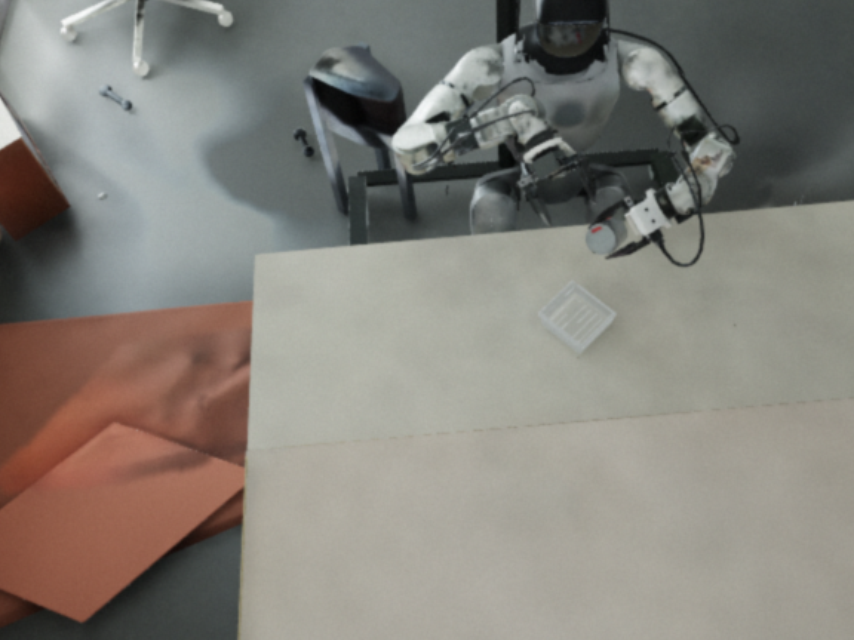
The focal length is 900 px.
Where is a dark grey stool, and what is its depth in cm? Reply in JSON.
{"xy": [369, 88], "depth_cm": 217.4}
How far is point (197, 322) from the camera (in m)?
2.500
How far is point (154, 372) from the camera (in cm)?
242.8
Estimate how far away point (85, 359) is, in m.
2.462
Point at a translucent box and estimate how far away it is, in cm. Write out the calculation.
Pixel: (577, 308)
Opposite edges: (553, 298), (598, 334)
Span in pixels = sqrt((598 - 553)^2 + (334 - 298)^2) = 58 px
Physical span ≈ 10.1 cm
Distance = focal length * physical span / span in pixels = 900 * 10.1 / 58 = 156.7 cm
